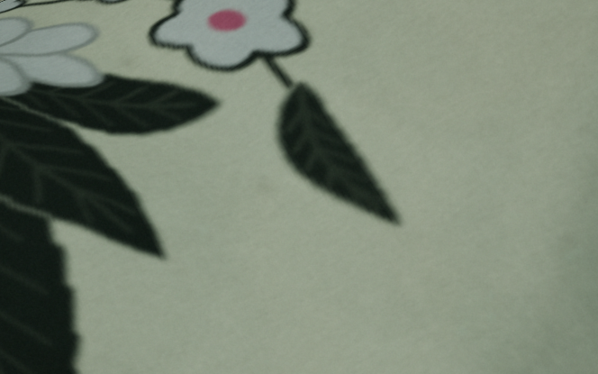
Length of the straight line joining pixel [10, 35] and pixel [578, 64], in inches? 7.8
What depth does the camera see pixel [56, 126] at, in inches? 35.1
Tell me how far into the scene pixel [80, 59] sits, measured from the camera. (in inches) 36.3
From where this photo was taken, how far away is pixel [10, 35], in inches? 36.8
